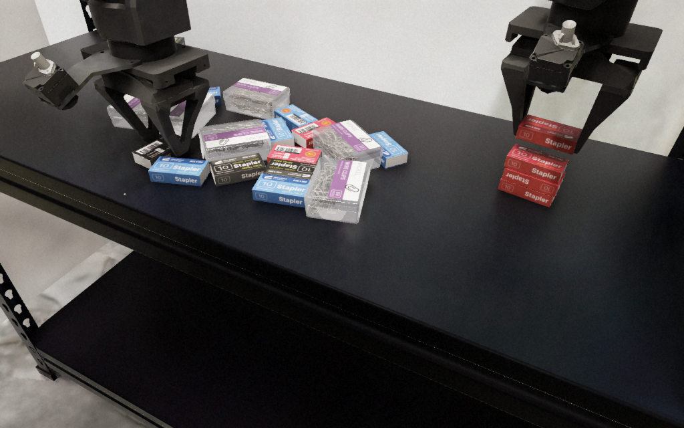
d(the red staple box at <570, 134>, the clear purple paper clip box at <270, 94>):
332 millimeters.
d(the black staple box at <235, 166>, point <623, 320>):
354 millimeters.
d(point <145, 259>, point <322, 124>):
661 millimeters.
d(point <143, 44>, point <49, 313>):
872 millimeters.
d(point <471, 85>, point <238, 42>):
360 millimeters.
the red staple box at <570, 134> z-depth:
411 millimeters.
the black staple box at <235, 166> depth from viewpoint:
461 millimeters.
